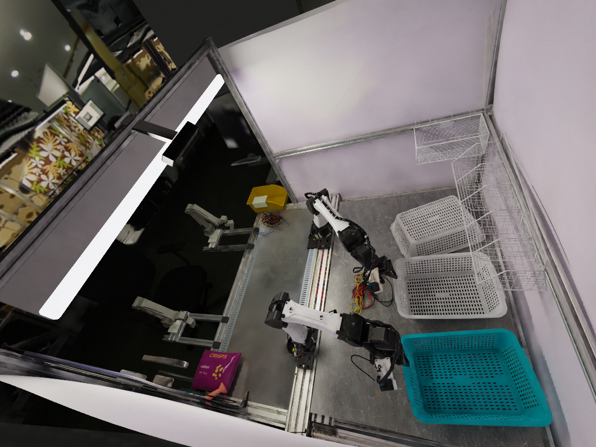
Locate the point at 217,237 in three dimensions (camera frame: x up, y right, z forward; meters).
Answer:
(-0.103, -0.552, 1.820)

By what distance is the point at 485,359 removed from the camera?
0.94 metres

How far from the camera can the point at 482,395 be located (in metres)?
0.88

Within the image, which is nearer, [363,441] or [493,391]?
[493,391]

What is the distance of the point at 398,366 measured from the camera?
1.02 metres

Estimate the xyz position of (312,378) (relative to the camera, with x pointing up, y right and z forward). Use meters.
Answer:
(-0.644, 0.060, 1.098)

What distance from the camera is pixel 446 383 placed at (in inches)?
36.69

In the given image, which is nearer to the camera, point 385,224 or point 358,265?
point 358,265

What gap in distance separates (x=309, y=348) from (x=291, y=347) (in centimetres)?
14.8

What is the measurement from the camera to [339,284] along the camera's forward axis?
1.32m

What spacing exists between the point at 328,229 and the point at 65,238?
1151 millimetres

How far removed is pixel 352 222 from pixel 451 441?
0.77 meters

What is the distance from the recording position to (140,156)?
77.0cm

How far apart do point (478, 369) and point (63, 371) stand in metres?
1.19

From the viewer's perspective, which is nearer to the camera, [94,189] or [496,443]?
[94,189]

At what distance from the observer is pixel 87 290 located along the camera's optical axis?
174.0cm

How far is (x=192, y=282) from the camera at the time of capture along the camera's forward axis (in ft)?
6.92
